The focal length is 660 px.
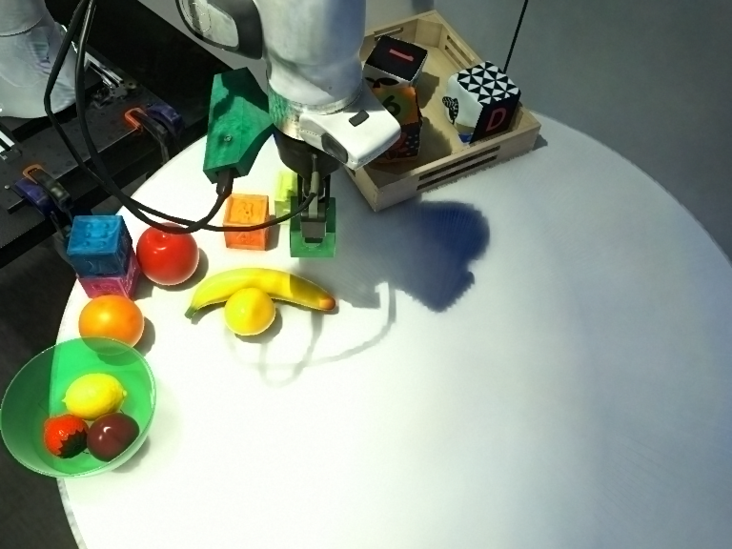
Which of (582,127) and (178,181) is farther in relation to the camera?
(582,127)

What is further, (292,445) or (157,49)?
(157,49)

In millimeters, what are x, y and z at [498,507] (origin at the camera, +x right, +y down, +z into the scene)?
(145, 256, 721)

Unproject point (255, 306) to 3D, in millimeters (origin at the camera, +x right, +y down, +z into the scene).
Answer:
(-130, 38, 777)

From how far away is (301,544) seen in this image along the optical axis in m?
0.687

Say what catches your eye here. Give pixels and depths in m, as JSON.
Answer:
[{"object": "yellow banana", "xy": [294, 286], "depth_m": 0.816}, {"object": "blue cube", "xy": [100, 235], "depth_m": 0.752}, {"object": "patterned block", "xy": [477, 95], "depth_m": 0.956}, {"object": "round yellow fruit", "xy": [253, 315], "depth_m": 0.772}, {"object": "toy apple", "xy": [163, 251], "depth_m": 0.788}, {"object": "red strawberry", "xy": [70, 432], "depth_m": 0.690}]

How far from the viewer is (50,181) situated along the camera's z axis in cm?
95.3

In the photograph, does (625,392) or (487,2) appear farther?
(487,2)

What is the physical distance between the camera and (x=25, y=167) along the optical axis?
1003mm

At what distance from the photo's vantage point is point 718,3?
106.0 centimetres

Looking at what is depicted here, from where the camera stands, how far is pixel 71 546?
164.3cm

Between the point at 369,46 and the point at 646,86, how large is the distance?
0.546 metres

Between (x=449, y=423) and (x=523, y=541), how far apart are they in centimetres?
14.8

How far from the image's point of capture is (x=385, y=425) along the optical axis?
762mm

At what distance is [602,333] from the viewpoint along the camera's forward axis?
84.9 cm

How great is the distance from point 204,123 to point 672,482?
0.876 m

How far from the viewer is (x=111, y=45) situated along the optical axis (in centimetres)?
118.5

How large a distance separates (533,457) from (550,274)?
25.7cm
